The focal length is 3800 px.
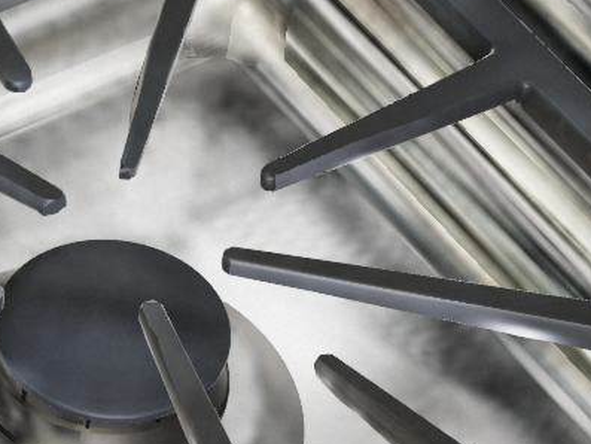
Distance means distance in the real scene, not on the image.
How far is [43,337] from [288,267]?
70 millimetres

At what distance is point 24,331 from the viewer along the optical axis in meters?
1.01

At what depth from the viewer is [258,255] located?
0.99 metres

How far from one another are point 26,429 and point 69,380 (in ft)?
0.06

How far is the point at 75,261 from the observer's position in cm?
102.8

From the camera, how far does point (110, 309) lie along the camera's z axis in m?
1.02

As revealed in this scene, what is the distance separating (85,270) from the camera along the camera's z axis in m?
1.03

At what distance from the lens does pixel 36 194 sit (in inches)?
39.27

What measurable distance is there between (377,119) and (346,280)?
0.06m

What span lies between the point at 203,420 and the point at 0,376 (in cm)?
8.0

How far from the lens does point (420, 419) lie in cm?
96.0

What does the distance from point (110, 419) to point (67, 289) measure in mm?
45

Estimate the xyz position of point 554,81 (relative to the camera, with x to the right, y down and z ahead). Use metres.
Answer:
(0.072, -0.039, 1.051)

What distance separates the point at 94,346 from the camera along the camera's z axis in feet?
3.31

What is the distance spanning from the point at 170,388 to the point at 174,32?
0.13 metres

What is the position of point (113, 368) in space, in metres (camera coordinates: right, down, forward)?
(-0.048, 0.039, 1.003)

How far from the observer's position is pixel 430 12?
1.08 metres

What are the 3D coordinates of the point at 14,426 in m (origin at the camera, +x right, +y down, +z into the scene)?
(-0.075, 0.054, 1.007)
